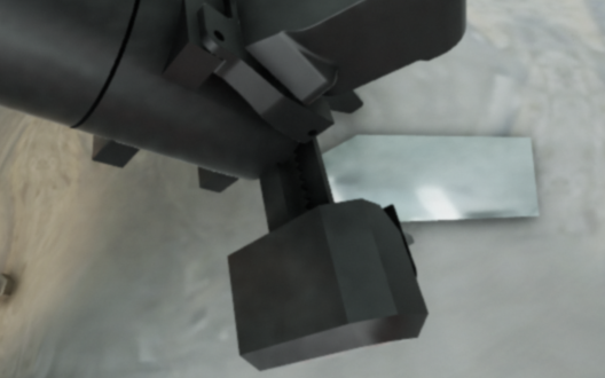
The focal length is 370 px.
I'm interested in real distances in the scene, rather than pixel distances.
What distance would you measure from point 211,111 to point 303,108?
2.6 cm

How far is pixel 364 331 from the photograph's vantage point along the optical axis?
9.5cm

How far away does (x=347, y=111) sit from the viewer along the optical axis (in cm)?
23.5

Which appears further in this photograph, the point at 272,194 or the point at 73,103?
the point at 272,194

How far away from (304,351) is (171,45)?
0.09 m

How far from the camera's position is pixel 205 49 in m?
0.09

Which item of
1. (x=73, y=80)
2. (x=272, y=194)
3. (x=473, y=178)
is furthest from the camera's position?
(x=473, y=178)

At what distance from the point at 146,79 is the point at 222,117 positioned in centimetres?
2.5

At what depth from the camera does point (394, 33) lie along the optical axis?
0.10 m

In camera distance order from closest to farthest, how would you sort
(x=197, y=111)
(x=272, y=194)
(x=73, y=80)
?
(x=73, y=80) < (x=197, y=111) < (x=272, y=194)

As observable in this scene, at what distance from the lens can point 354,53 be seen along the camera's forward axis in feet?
0.33

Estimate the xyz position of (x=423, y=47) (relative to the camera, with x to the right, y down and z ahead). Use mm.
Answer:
(33, -39, 104)

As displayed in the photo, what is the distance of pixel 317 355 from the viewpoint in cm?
10.3

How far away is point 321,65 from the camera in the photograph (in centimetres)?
10.0

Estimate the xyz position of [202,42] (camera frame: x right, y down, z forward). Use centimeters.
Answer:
(-2.4, -3.5, 8.9)

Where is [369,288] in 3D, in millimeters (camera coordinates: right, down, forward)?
(17, 26, 98)

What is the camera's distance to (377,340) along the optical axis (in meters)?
0.10

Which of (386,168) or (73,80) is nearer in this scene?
(73,80)

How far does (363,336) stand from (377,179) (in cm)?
12.8

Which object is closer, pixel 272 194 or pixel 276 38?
pixel 276 38

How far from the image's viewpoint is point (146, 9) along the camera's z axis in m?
0.09

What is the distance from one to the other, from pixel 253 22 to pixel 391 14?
3.5 centimetres

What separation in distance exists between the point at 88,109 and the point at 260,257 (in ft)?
0.21
